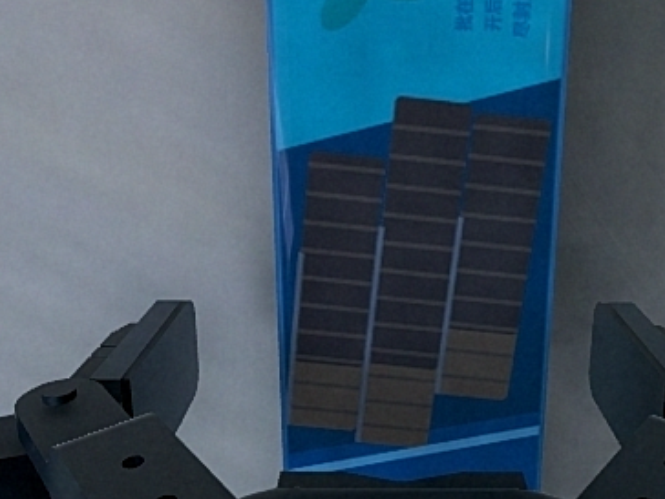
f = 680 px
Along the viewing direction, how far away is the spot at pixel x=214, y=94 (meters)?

Around 0.164 meters

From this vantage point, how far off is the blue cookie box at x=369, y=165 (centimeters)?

Around 12.3 centimeters

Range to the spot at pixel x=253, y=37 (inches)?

Around 6.3 inches

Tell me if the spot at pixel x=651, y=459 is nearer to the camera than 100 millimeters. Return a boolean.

True

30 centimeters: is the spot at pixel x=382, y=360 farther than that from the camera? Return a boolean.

False

